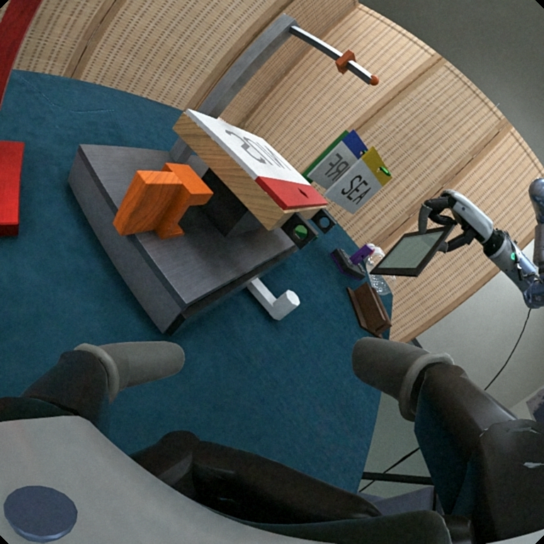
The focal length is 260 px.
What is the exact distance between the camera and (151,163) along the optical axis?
0.682 ft

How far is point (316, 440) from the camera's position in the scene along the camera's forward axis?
18.2 centimetres

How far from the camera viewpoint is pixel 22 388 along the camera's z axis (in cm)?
7.4

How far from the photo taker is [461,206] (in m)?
0.321

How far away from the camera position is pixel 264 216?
0.522 ft

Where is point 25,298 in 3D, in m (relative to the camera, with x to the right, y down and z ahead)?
(-0.138, 0.015, 0.100)

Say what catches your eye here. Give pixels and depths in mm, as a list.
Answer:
- brown wooden rack [363, 297]: 437 mm
- orange block [169, 193]: 137 mm
- sea sign [350, 197]: 423 mm
- dark framed translucent panel [404, 253]: 377 mm
- rectangular wooden board [218, 159]: 160 mm
- red white rectangular panel [297, 190]: 200 mm

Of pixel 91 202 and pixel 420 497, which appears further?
pixel 420 497

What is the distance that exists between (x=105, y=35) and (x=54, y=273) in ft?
3.055

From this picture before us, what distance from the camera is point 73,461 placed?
14 mm

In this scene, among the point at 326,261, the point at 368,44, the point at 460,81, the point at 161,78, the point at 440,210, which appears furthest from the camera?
the point at 368,44

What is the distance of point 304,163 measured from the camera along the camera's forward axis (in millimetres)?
1229

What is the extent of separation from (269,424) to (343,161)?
400 millimetres

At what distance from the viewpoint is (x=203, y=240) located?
0.623 feet

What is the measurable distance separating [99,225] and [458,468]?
0.213 meters

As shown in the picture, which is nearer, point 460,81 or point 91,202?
point 91,202

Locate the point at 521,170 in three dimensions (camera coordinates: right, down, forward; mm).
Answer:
(1176, -479, 759)

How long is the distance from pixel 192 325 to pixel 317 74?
1.412 meters
